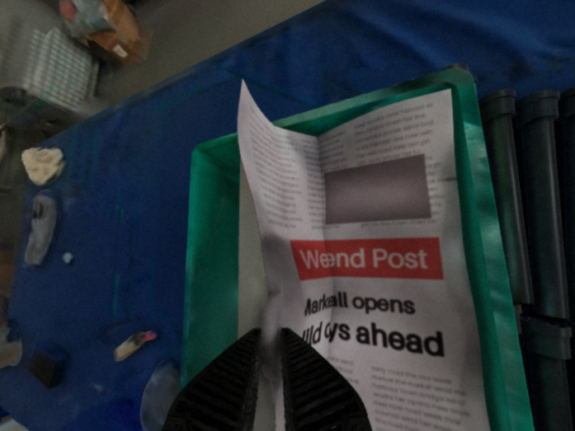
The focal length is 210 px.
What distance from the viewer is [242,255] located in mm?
143

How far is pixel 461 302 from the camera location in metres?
0.166

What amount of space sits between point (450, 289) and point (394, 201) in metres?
0.081

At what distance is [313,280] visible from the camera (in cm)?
18.2

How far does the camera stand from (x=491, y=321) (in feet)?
0.496

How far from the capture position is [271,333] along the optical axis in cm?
10.9

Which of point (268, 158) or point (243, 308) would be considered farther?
point (268, 158)

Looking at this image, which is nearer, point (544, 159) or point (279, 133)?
point (279, 133)

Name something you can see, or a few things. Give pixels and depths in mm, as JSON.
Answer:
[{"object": "beige cylinder", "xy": [126, 351], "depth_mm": 451}, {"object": "small dark box", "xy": [45, 363], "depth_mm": 569}, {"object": "tube", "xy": [542, 180], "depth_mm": 248}]

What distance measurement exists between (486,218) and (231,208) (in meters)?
0.293

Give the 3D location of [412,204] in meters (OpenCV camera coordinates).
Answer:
(0.106, -0.009, 0.186)

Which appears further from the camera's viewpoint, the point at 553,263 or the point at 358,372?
the point at 553,263

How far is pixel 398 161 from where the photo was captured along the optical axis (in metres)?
0.196

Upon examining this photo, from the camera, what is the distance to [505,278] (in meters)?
0.151

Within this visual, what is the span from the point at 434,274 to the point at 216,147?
0.274 meters

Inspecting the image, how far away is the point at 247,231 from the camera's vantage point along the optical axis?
0.143m

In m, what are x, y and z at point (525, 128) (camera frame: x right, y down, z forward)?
(0.280, -0.103, 0.265)

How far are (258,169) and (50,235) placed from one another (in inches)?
39.35
